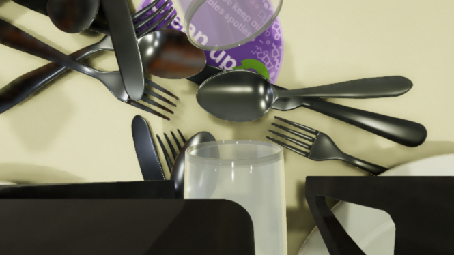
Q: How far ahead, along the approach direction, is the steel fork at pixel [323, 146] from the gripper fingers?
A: roughly 33 mm
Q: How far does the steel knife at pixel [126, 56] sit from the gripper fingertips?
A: roughly 129 mm
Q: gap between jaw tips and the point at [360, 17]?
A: roughly 166 mm
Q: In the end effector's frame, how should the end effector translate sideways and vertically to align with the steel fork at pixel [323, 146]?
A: right: 70 mm; up: 22 mm
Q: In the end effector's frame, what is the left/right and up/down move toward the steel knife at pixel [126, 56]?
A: left: 87 mm; up: 93 mm
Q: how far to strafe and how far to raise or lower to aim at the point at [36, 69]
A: left: 160 mm; up: 83 mm
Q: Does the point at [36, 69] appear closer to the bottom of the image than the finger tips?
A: no
